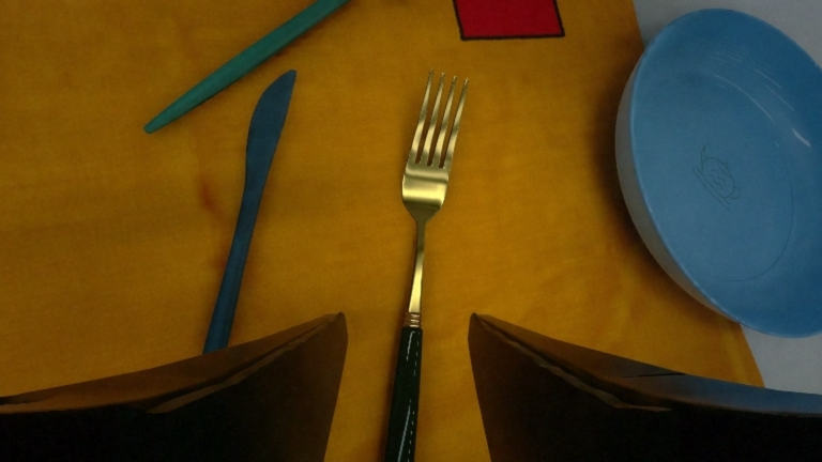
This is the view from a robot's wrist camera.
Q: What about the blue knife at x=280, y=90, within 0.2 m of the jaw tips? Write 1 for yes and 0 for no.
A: 1
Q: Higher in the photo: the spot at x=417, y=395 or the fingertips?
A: the fingertips
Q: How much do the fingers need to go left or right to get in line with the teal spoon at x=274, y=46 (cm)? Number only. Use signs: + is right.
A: -6.5
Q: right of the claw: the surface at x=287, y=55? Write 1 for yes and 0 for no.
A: 0
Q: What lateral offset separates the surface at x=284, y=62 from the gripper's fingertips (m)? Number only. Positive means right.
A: -0.063
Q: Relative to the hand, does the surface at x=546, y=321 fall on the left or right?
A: right
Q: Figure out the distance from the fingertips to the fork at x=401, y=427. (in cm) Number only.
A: 9.0
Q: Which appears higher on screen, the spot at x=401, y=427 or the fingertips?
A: the fingertips
